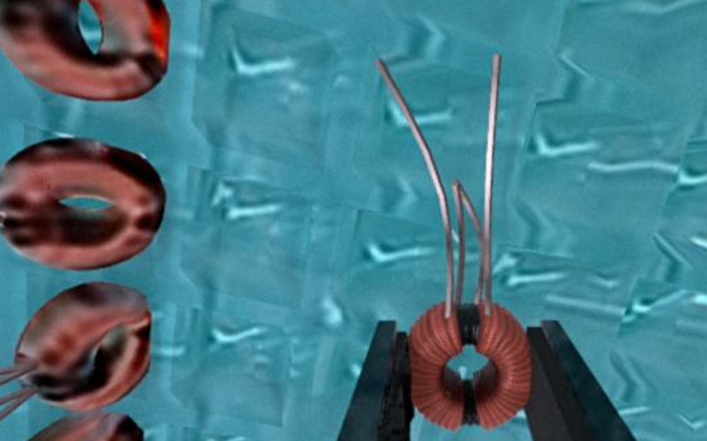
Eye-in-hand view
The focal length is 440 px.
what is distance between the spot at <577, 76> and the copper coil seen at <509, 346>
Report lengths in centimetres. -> 5.5 cm
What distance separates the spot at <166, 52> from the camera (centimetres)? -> 9.7 cm
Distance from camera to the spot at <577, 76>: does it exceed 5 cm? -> yes
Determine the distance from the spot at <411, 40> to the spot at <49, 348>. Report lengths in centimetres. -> 9.2 cm
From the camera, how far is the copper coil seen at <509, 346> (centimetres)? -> 8.1 cm
